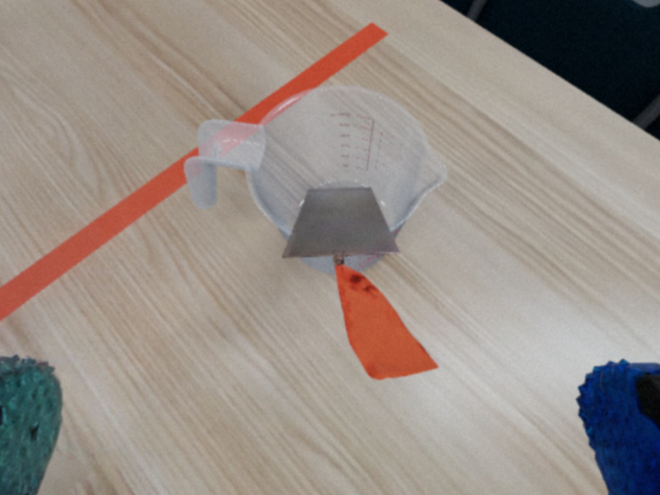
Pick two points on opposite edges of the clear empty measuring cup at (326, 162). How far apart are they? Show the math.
Real size: about 13.5 cm
Edge pixels: (184, 166), (441, 160)
Size in pixels = sqrt((441 - 184)^2 + (166 - 160)^2) = 257 px
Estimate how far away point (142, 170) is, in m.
0.330
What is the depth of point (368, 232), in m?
0.199
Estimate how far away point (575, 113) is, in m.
0.349
